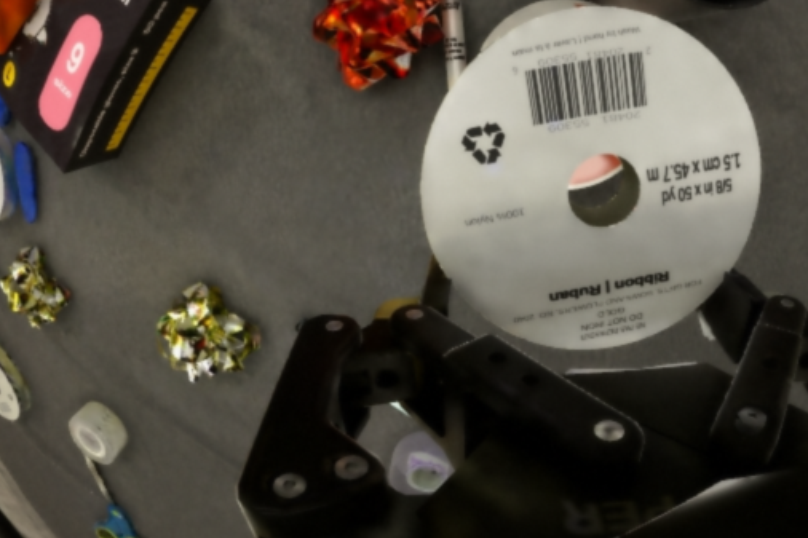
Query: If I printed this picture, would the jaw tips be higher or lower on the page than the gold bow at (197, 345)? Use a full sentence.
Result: In the picture, the jaw tips appear higher than the gold bow at (197, 345).
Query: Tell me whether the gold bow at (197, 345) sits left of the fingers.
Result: Yes.
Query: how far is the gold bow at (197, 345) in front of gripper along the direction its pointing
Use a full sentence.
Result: The remaining forward travel before the fingers are even with the gold bow at (197, 345) is 0.080m.
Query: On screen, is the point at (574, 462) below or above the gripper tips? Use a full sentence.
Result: In the image, the point at (574, 462) is below the gripper tips.
